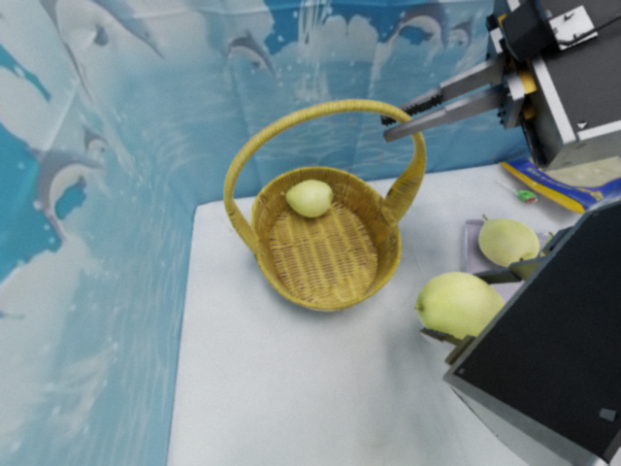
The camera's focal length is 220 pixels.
**Question:** Between the spot at <588, 351> and the spot at <470, 341>, how much farther out is the latter?
**Answer:** about 6.0 centimetres

**Question:** Taking 23 centimetres as the threshold, is the pale yellow pear at <518, 241> beyond it from the camera? Yes or no?
**Answer:** yes

**Question:** What distance is the yellow wicker basket at <352, 233> from the camera at?
**Answer:** about 44.4 centimetres

**Question:** Quick one: depth of the spot at <309, 222>?
**Answer:** about 45.9 centimetres

**Question:** What's the depth of the spot at <416, 159> in this frame?
**Answer:** about 27.5 centimetres

